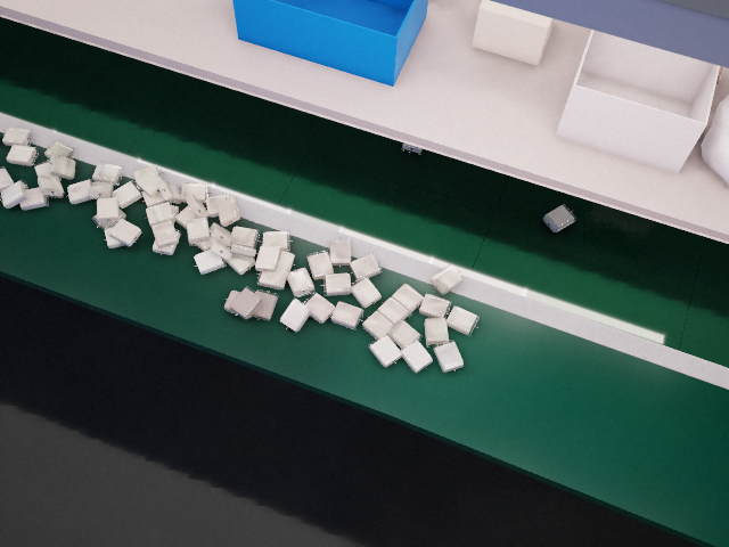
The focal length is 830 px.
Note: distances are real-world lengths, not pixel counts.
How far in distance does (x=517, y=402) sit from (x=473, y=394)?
80 mm

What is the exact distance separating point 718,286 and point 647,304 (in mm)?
151

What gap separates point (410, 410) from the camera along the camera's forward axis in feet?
4.851

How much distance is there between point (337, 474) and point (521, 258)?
0.850 m

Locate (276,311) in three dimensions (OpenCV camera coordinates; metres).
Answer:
(-0.166, 0.072, 1.567)

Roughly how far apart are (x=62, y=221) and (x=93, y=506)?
832 millimetres

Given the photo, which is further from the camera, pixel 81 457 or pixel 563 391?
pixel 81 457

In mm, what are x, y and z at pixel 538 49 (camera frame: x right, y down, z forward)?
(269, -346, 1288)

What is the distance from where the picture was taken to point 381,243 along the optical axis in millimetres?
1646

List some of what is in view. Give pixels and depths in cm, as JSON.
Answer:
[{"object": "white block", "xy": [445, 275], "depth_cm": 159.2}]

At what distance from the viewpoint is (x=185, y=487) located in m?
2.135

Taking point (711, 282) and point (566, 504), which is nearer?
point (711, 282)

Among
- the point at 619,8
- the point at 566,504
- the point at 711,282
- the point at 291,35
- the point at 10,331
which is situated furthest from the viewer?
the point at 10,331

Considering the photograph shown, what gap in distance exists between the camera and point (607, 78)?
51.22 inches

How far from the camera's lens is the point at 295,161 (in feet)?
5.703

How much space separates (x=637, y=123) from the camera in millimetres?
1169

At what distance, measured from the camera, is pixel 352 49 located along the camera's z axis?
1.253 metres

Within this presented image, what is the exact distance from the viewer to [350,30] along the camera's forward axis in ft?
4.006
